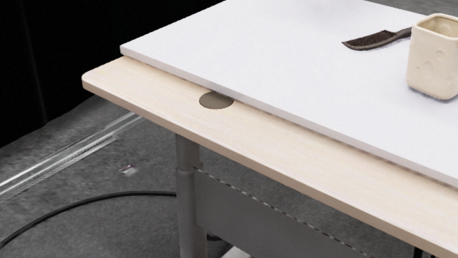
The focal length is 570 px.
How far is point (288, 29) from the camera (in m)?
1.141
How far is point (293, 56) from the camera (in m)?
1.033
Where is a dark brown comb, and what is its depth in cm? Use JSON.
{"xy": [373, 42], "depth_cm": 107.2}
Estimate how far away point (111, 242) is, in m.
1.477
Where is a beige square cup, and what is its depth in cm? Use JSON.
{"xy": [437, 63], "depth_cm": 86.5}
